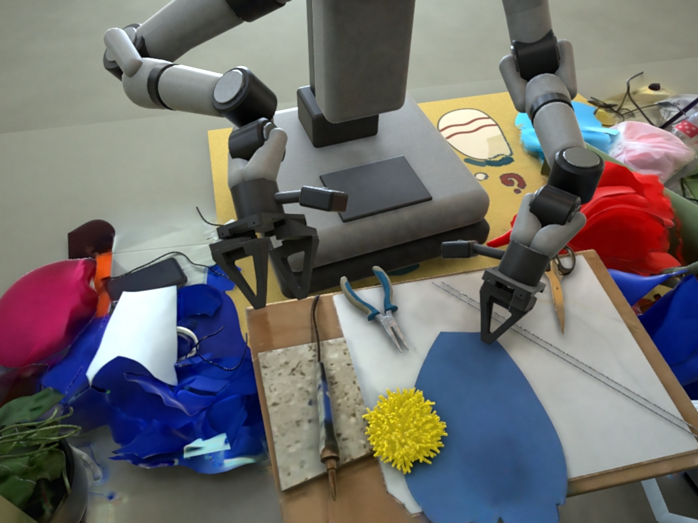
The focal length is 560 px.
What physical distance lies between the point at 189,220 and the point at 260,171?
30.72 inches

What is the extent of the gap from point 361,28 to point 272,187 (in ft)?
1.476

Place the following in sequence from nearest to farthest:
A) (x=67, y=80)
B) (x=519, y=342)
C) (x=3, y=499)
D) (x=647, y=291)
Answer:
(x=3, y=499) < (x=519, y=342) < (x=647, y=291) < (x=67, y=80)

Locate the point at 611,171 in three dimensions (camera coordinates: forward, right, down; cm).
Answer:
(118.9, 55.8, -19.2)

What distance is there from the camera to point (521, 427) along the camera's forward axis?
71.1 cm

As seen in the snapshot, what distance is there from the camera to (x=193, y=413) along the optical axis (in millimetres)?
983

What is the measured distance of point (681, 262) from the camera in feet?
4.165

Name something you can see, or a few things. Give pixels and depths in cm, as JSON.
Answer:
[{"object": "magenta bag", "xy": [32, 311], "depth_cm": 111.9}, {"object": "crumpled blue sheet", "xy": [193, 303], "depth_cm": 116.5}, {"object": "soldering iron", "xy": [328, 459], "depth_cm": 65.5}, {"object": "yellow pompom", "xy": [395, 436], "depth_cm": 67.0}, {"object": "white board", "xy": [607, 432], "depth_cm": 71.0}, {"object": "white sheet", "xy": [150, 340], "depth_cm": 108.0}]

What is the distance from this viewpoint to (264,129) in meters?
0.674

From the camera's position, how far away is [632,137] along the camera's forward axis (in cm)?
152.6

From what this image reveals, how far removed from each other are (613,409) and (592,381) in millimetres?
44

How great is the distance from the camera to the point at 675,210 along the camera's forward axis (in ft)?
4.177

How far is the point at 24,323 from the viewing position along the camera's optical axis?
110.2 centimetres

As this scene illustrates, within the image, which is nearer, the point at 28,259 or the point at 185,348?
the point at 185,348

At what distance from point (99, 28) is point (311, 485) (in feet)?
6.294

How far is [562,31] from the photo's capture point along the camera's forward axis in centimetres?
203.1

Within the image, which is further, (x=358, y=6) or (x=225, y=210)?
(x=225, y=210)

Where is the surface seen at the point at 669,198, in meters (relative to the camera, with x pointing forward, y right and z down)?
(1.292, 0.739, -0.146)
